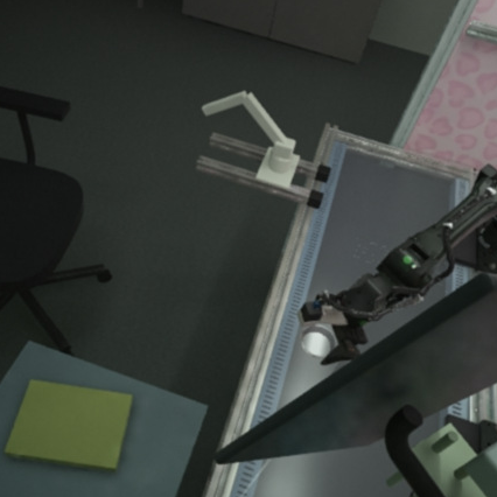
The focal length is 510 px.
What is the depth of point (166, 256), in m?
2.150
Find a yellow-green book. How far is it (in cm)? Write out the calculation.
Pixel: (81, 414)
Edge pixels: (16, 417), (124, 433)
Span in pixels = √((124 - 16)² + (433 - 417)²) = 109 px
Actual span ≈ 21.1 cm
Depth = focal length × actual span / span in pixels = 510 × 21.1 / 109 = 98.7 cm
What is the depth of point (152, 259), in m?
2.129
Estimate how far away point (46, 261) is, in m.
1.467
